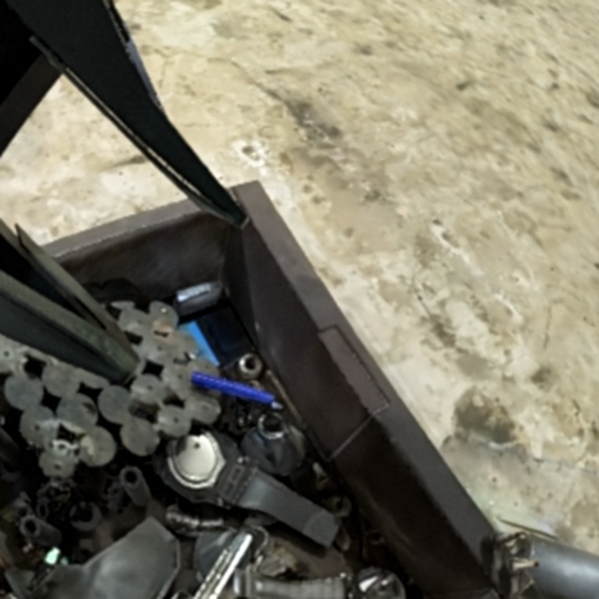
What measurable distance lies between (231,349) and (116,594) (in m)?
0.19

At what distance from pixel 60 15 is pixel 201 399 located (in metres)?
0.26

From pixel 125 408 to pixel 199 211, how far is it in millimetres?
125

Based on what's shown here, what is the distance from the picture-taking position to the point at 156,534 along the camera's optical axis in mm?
268

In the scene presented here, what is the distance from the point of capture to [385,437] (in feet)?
0.91

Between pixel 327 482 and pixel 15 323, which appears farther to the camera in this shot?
pixel 327 482

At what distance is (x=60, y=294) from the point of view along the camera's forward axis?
0.13 meters

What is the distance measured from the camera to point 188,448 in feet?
1.01

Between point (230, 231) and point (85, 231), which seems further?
point (230, 231)

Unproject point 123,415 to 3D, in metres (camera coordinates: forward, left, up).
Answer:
(0.287, 0.101, -0.062)

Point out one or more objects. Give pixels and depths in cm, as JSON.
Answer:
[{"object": "wristwatch", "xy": [211, 469], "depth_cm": 30.5}, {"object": "grey perforated plate", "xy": [118, 406], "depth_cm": 28.8}]

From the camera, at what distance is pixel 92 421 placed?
0.28 metres

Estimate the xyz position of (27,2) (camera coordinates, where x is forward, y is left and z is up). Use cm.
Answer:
(8.4, 5.6, 5.5)

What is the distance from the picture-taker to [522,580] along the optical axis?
24.2 cm

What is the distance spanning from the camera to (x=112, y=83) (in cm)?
9.7

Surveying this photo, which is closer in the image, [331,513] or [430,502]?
[430,502]

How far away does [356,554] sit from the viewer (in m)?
0.32

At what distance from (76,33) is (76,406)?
0.23 meters
